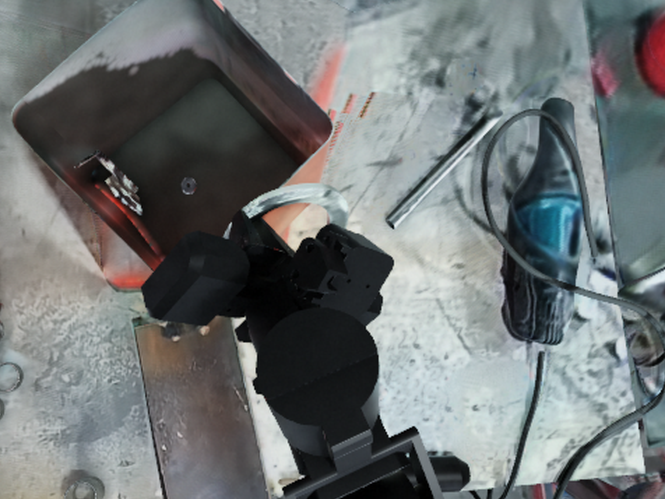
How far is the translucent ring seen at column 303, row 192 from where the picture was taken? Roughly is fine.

42 cm.

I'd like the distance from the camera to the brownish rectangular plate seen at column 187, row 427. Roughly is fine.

I'd estimate 65 cm.

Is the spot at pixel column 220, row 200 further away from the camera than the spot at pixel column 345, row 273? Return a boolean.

true

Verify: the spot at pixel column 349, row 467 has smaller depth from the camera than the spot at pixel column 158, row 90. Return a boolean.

true

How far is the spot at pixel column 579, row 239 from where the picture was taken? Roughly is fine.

Depth: 73 cm.

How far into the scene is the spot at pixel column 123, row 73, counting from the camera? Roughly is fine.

The spot at pixel column 123, row 73 sits about 61 cm away.

